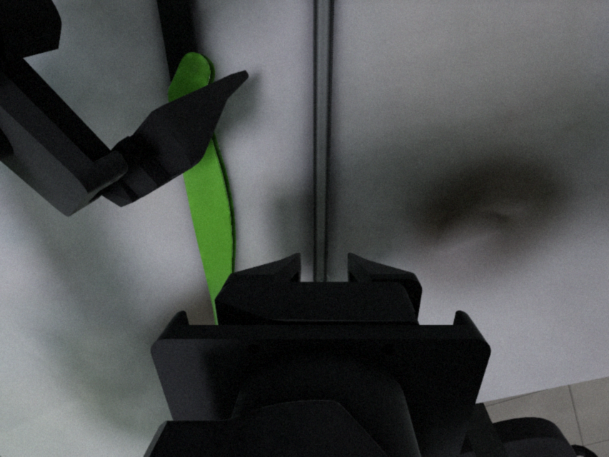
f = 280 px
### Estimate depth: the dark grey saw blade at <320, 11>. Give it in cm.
15.3 centimetres.

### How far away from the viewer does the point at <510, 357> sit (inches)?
10.2 inches.

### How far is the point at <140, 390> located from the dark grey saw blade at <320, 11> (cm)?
38.8 centimetres.

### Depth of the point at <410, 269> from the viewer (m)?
0.228 metres.

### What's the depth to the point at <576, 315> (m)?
0.233 metres.

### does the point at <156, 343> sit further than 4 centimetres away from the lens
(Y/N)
Y.

